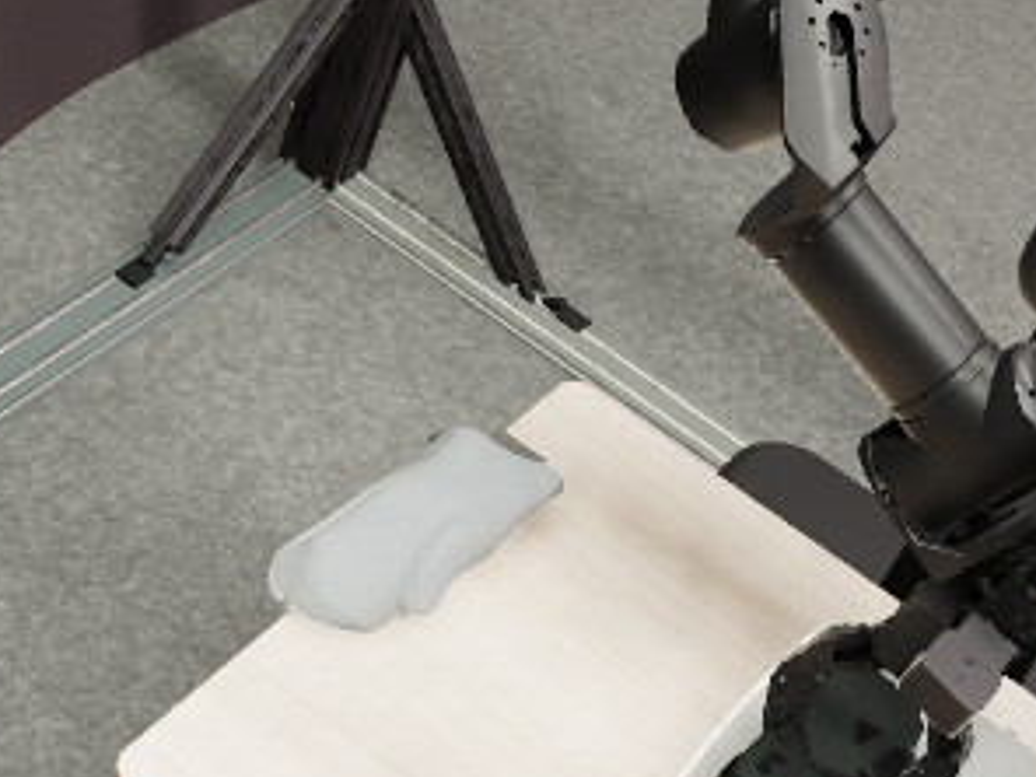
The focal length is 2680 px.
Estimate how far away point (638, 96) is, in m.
3.560
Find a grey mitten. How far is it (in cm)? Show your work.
Location: (432, 533)
Opposite edges: (378, 480), (453, 587)
Span in pixels = √((453 - 378)² + (587 - 480)²) = 131 px
Actual span ≈ 9.5 cm
Depth = focal length × actual span / span in pixels = 2680 × 9.5 / 131 = 194.4 cm
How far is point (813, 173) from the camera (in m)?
1.513
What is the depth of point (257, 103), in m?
2.973
